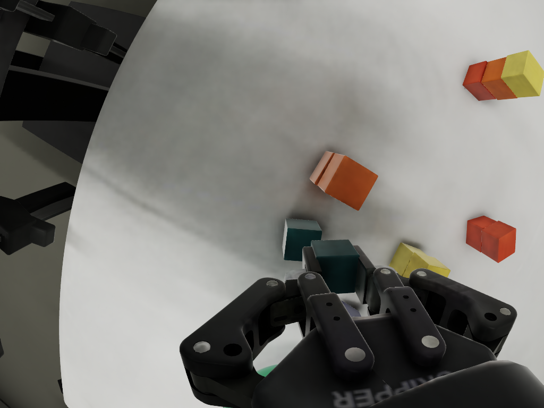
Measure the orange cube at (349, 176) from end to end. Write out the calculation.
Actual size ≈ 2.6 cm
Edges: (337, 199), (357, 162)
Size in pixels = sqrt((357 - 337)^2 + (199 - 162)^2) = 42 px
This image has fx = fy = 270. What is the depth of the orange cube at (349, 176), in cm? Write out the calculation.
Depth = focal length * actual size / size in pixels = 270 * 2.6 / 42 = 16.7 cm
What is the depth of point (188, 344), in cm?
7.5
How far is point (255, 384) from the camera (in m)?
0.07
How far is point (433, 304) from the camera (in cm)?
11.2
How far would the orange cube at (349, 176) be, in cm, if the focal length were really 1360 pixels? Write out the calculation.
Depth = focal length * actual size / size in pixels = 1360 * 2.6 / 42 = 84.2 cm
